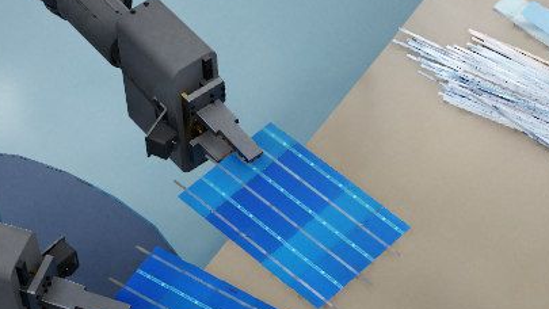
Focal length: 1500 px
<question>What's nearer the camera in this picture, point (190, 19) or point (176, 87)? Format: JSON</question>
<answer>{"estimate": "point (176, 87)"}</answer>
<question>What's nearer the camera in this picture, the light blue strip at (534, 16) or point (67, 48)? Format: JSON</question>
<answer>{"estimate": "light blue strip at (534, 16)"}</answer>
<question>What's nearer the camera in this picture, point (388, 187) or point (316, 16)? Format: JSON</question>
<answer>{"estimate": "point (388, 187)"}</answer>
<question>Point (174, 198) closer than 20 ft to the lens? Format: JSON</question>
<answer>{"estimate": true}</answer>
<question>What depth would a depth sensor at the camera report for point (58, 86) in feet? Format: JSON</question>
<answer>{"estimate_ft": 7.5}</answer>
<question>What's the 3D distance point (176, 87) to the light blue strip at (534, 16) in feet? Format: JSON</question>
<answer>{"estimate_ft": 1.1}</answer>
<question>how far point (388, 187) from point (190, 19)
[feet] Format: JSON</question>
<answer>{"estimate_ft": 3.9}</answer>
